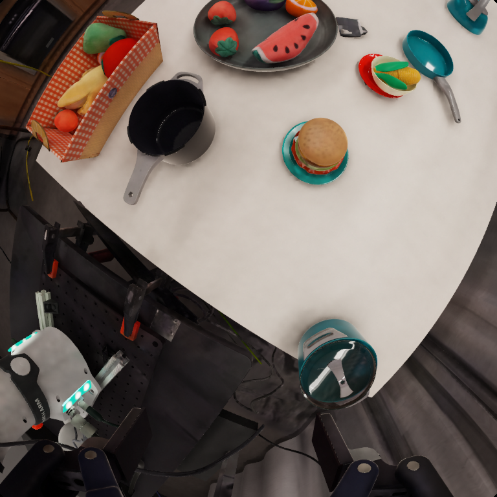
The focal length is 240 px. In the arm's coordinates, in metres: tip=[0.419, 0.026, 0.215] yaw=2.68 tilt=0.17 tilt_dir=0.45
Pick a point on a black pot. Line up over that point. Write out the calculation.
Black pot: at (182, 120)
Going straight down, the gripper lands at: (260, 289)
Error right in the picture ≈ -0.127 m
Error up in the picture ≈ 0.272 m
Picture right, in the arm's axes = (cos(yaw), sin(yaw)) = (cos(2.68), sin(2.68)) = (-0.895, 0.445)
Picture up, in the arm's axes = (-sin(yaw), cos(yaw)) = (-0.445, -0.895)
Move = error right × picture right + error up × picture up = -0.127 × (-0.895, 0.445) + 0.272 × (-0.445, -0.895) = (-0.007, -0.300) m
Target = tip + move = (0.419, 0.026) + (-0.007, -0.300) = (0.412, -0.274) m
Distance to move = √((-0.007)² + (-0.300)²) = 0.300 m
Already lined up (within 0.02 m)? 0.300 ≥ 0.02, so no
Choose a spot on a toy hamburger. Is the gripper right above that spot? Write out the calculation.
Toy hamburger: at (309, 143)
Going straight down, the gripper lands at: (260, 289)
Error right in the picture ≈ 0.063 m
Error up in the picture ≈ 0.202 m
Picture right, in the arm's axes = (cos(yaw), sin(yaw)) = (cos(2.68), sin(2.68)) = (-0.895, 0.445)
Picture up, in the arm's axes = (-sin(yaw), cos(yaw)) = (-0.445, -0.895)
Move = error right × picture right + error up × picture up = 0.063 × (-0.895, 0.445) + 0.202 × (-0.445, -0.895) = (-0.146, -0.153) m
Target = tip + move = (0.419, 0.026) + (-0.146, -0.153) = (0.273, -0.127) m
Distance to move = √((-0.146)² + (-0.153)²) = 0.211 m
Lined up (within 0.02 m)? 0.211 ≥ 0.02, so no
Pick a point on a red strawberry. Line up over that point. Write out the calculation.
Red strawberry: at (219, 43)
Going straight down, the gripper lands at: (260, 289)
Error right in the picture ≈ -0.060 m
Error up in the picture ≈ 0.390 m
Picture right, in the arm's axes = (cos(yaw), sin(yaw)) = (cos(2.68), sin(2.68)) = (-0.895, 0.445)
Picture up, in the arm's axes = (-sin(yaw), cos(yaw)) = (-0.445, -0.895)
Move = error right × picture right + error up × picture up = -0.060 × (-0.895, 0.445) + 0.390 × (-0.445, -0.895) = (-0.120, -0.376) m
Target = tip + move = (0.419, 0.026) + (-0.120, -0.376) = (0.299, -0.350) m
Distance to move = √((-0.120)² + (-0.376)²) = 0.395 m
Already lined up (within 0.02 m)? 0.395 ≥ 0.02, so no
